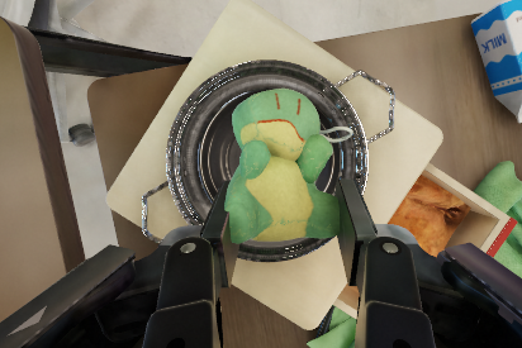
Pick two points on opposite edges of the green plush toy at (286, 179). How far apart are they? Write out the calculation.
Real size ≈ 6.0 cm
Edge pixels: (282, 240), (294, 91)
Apparent size = √((294 - 282)² + (240 - 91)²) = 149 px
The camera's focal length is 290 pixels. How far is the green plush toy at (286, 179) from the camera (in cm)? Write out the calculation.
Depth = focal length · real size / apparent size = 290 · 6.0 / 149 = 11.7 cm
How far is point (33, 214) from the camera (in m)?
0.15
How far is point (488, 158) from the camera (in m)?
0.29
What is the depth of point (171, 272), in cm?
6.9
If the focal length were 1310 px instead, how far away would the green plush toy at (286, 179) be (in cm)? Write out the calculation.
Depth = focal length · real size / apparent size = 1310 · 6.0 / 149 = 52.8 cm
